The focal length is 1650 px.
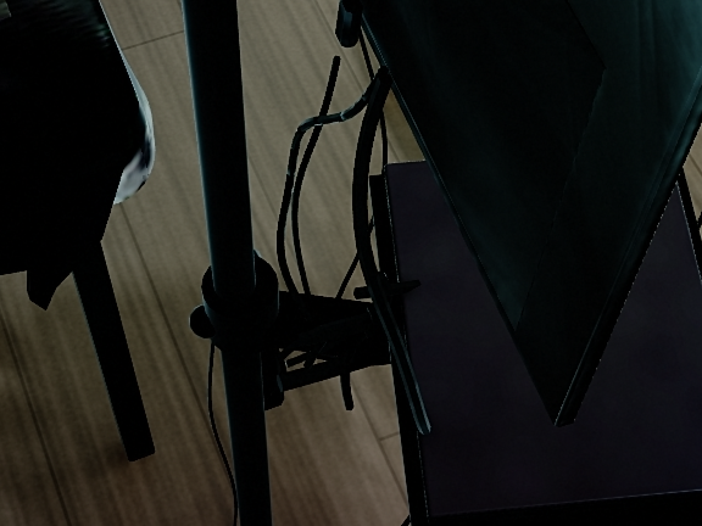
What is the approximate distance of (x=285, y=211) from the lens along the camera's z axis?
120.6 cm

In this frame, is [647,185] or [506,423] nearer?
[647,185]

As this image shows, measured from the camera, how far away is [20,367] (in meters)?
2.237

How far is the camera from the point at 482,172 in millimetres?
883

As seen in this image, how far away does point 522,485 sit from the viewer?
3.828ft

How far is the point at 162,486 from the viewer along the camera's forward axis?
213.5 cm

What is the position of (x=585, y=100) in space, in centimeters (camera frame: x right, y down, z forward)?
(10.8, -7.5, 76.0)

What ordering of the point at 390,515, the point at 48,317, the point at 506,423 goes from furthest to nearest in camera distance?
the point at 48,317 → the point at 390,515 → the point at 506,423

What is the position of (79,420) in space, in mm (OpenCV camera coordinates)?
(-358, 208, 2190)

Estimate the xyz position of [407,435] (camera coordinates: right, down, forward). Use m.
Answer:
(0.042, 0.128, 1.230)

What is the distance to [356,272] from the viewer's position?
2311 millimetres

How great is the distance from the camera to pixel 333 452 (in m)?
2.156

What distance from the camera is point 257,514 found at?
1.631m

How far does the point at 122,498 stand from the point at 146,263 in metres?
0.361

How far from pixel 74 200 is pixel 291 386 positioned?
32.7 cm

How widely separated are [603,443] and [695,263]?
175mm

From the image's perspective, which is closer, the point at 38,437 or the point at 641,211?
the point at 641,211

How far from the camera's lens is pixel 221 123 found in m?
1.084

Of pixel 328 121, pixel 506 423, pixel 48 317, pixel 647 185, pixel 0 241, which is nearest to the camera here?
pixel 647 185

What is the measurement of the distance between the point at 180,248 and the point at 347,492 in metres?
0.448

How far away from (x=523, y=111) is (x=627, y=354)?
0.446 m

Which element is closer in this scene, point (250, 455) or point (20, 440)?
point (250, 455)

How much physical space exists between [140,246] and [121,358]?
1.374ft
